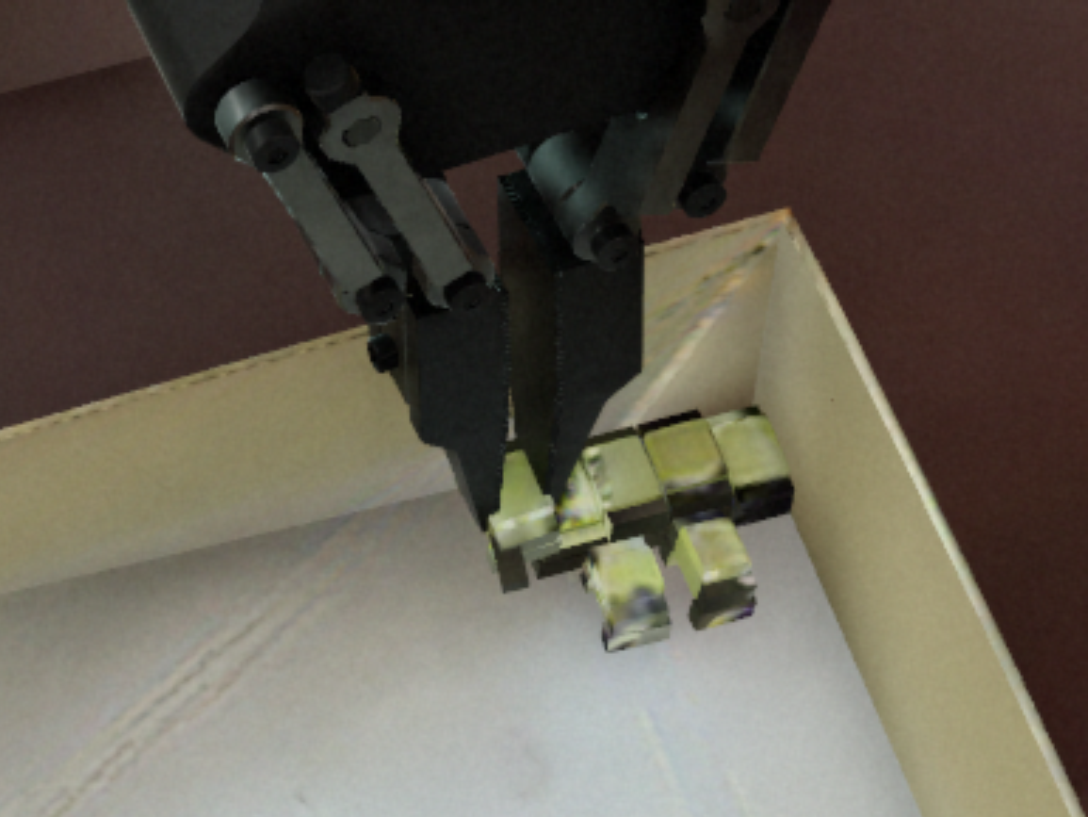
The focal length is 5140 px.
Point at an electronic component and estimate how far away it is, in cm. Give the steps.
Location: (524, 518)
Edges: (524, 452), (524, 587)
Size in the image = 587 - 452 = 135 px
True size: about 2.0 cm
Depth = focal length * true size / size in the image = 5140 * 2.0 / 135 = 76.1 cm
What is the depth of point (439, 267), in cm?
67.2
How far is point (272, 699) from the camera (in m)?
0.770
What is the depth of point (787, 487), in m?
0.775
